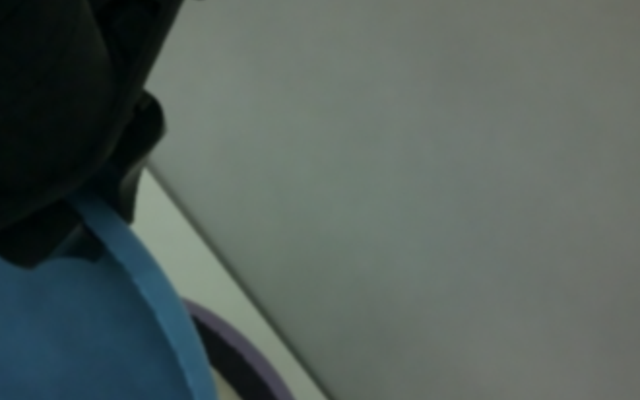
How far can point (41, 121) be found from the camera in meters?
0.147

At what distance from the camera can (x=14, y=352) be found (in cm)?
31.6

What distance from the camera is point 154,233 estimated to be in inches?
27.41

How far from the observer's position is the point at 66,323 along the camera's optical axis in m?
0.285

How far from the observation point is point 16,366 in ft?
1.050

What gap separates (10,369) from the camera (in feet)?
1.064

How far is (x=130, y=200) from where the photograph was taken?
0.234 metres

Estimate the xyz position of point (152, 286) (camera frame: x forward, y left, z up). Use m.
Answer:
(0.216, 0.053, -0.027)

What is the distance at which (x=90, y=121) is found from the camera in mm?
164

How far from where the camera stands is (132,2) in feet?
0.630

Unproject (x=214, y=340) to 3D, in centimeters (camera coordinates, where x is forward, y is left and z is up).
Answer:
(40.0, 6.2, -8.2)
